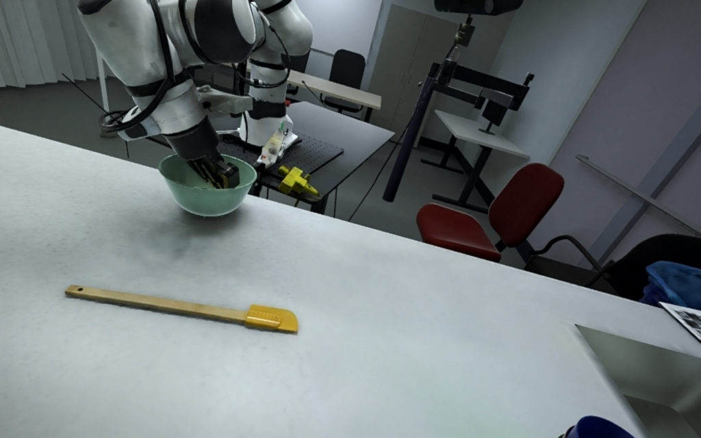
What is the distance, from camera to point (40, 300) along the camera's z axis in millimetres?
379

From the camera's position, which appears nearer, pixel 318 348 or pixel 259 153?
pixel 318 348

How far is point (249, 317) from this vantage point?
422 mm

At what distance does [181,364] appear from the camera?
0.356 m

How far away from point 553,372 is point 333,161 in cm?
92.1

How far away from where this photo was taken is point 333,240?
651 millimetres

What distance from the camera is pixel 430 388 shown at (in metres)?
0.412

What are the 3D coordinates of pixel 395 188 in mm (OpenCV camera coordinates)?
(174, -118, 1229)

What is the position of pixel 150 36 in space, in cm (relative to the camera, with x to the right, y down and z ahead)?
(-25.5, -23.3, 40.4)

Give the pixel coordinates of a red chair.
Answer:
(468, 236)

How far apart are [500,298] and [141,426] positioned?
59.5 centimetres

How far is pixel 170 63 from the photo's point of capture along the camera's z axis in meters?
0.426

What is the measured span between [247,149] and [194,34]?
605 mm

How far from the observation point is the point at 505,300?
0.627 metres

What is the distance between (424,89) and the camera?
1059mm

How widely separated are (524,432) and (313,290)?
1.098 feet

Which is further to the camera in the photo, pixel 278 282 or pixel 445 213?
pixel 445 213

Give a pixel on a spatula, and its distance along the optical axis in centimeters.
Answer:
[268, 315], 43.5 centimeters
